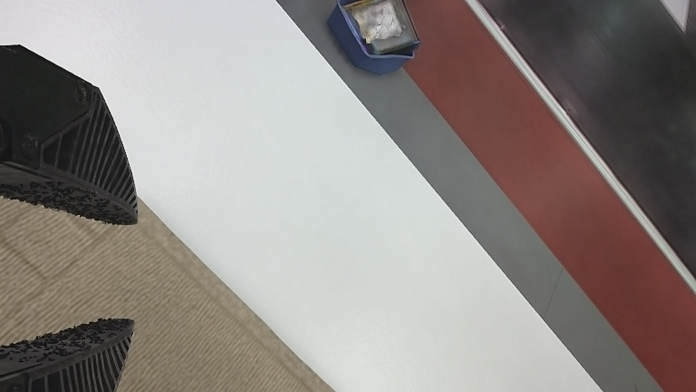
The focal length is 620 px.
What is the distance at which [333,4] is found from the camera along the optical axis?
6.756 ft

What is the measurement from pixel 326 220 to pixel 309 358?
0.307 ft

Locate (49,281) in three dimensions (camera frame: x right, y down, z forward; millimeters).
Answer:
(-129, 37, 265)

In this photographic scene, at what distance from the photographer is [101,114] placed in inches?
6.38

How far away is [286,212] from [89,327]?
20.2cm

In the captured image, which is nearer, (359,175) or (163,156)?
(163,156)

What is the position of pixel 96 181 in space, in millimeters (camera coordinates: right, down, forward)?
(-64, -4, 158)

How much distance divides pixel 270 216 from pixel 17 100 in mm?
247

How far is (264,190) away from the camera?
0.374 m

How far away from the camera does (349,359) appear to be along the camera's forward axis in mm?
357

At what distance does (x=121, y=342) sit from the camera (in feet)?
0.579

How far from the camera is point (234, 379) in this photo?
0.299 metres

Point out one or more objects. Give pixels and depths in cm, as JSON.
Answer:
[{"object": "blue bin", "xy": [389, 63], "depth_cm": 200.7}, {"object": "paper", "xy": [386, 21], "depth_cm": 197.8}]

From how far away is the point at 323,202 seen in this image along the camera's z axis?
402 mm

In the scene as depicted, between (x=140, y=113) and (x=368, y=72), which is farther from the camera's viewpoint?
(x=368, y=72)

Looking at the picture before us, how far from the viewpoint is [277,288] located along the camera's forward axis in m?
0.347

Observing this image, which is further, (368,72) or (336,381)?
(368,72)

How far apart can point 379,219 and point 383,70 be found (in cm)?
164.3
